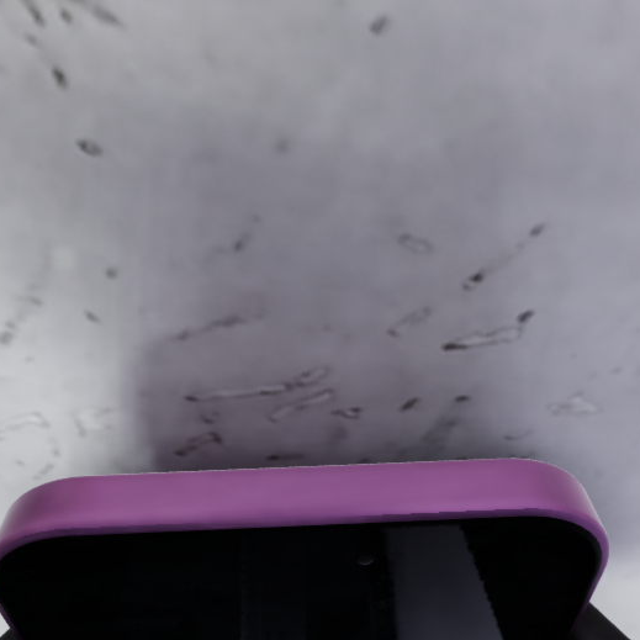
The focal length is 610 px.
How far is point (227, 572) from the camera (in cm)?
6.8
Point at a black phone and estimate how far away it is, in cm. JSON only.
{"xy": [199, 572], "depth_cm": 6.7}
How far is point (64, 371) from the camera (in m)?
0.082
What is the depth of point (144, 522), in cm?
6.2
